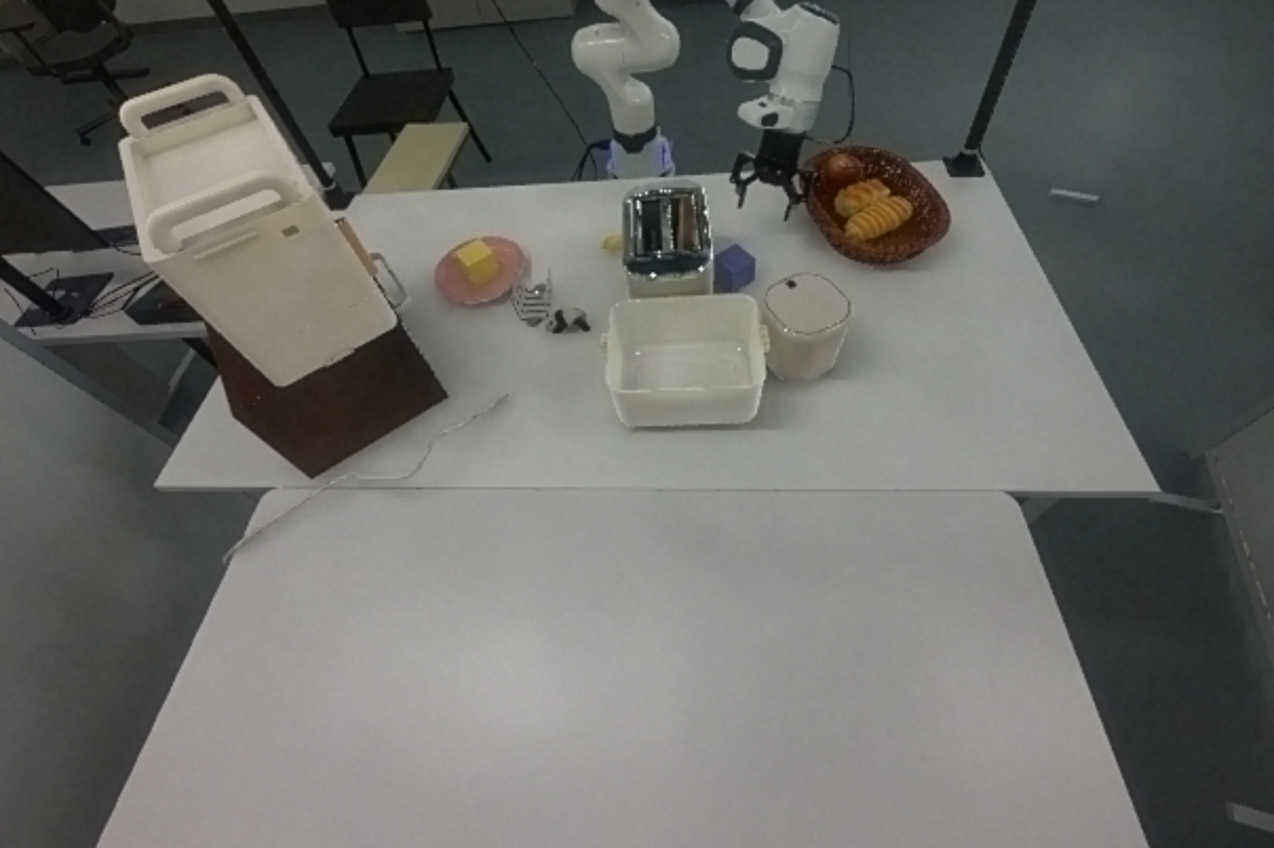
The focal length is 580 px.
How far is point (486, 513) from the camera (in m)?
0.91
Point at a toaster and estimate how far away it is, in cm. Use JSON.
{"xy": [661, 271], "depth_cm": 94.3}
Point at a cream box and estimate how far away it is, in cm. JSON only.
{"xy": [235, 205], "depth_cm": 75.1}
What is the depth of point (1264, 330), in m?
1.82
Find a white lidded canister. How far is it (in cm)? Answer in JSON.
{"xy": [798, 319], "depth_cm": 90.5}
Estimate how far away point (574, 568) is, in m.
0.84
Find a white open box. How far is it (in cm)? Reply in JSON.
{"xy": [699, 349], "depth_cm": 105.5}
